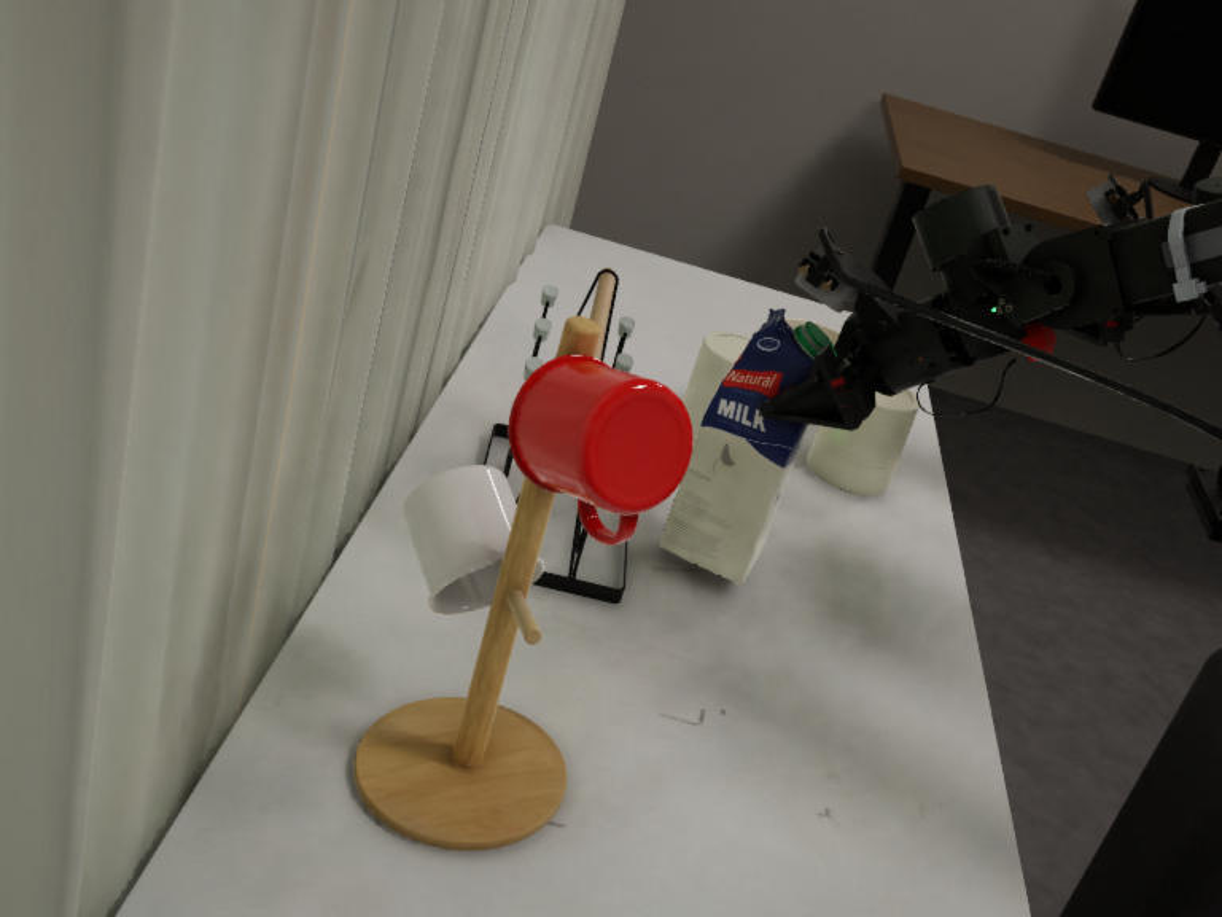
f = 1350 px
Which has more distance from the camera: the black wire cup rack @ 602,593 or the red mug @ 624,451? The black wire cup rack.
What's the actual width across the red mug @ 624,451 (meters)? 0.09 metres.
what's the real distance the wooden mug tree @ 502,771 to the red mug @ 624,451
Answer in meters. 0.29 metres.
